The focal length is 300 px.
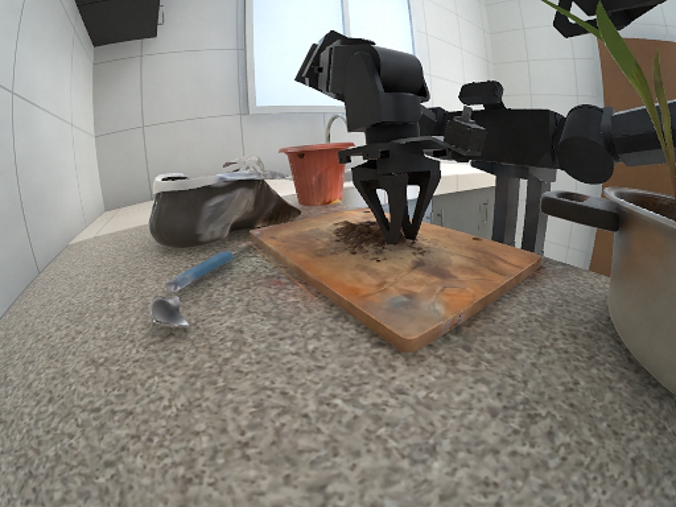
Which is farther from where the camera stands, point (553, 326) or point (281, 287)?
point (281, 287)

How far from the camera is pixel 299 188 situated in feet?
2.066

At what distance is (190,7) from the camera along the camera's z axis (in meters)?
0.893

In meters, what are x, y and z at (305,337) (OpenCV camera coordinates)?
(-0.022, 0.056, 0.196)

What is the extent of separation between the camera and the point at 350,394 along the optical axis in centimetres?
14.5

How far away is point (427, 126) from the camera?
0.638 meters

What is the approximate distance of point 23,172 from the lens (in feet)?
0.972

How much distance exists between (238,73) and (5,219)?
1167 millimetres

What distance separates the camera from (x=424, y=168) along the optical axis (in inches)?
10.82

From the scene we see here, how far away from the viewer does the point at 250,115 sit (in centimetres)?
121.9

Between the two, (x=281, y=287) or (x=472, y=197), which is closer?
(x=281, y=287)

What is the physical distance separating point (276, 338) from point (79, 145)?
0.990 meters

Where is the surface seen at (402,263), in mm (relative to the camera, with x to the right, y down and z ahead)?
(60, 9, 277)

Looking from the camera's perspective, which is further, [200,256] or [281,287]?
[200,256]

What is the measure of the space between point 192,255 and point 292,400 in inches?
11.77

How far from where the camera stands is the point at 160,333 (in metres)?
0.200

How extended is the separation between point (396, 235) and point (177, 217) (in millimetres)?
294
